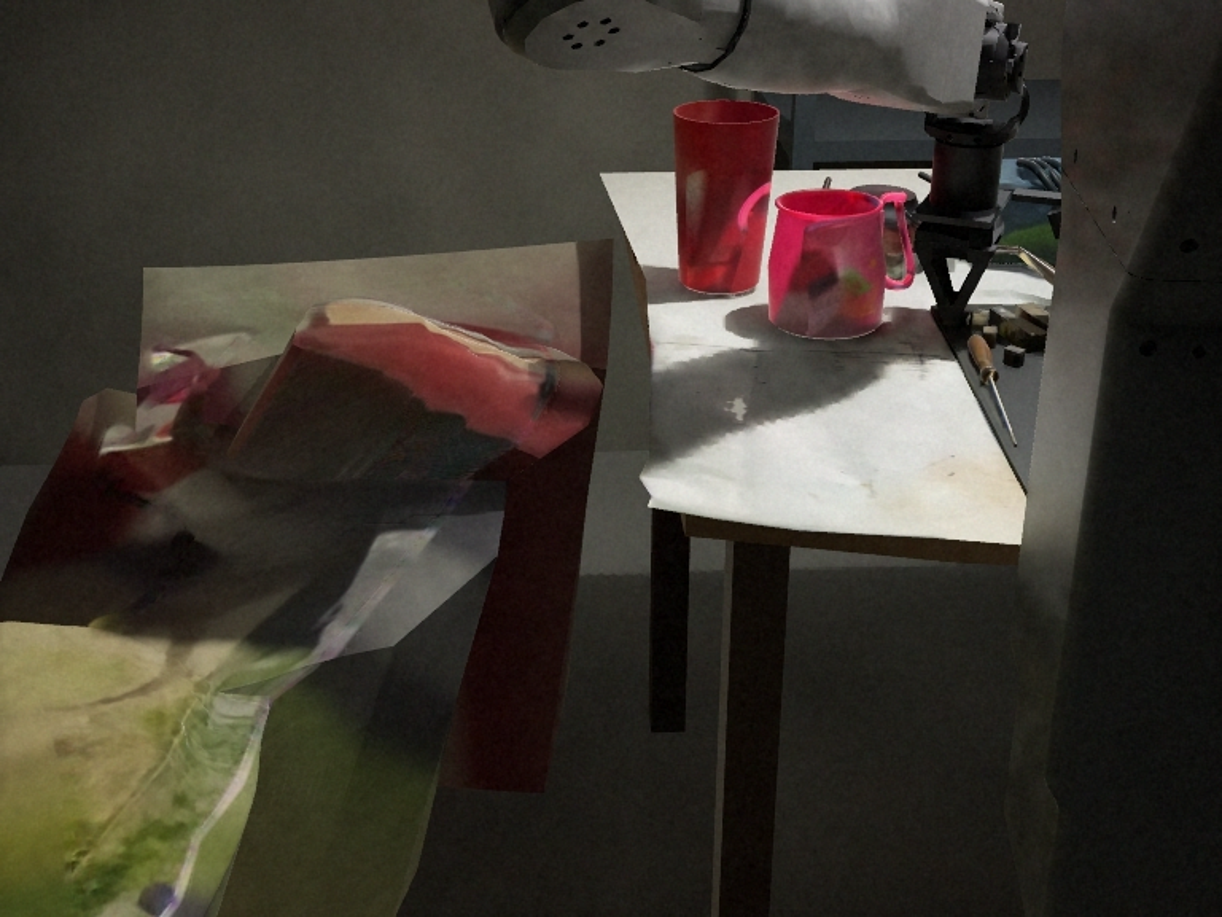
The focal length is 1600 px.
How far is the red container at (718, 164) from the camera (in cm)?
150.1
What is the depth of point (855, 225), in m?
1.354
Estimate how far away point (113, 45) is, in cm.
255.0
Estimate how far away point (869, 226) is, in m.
1.364
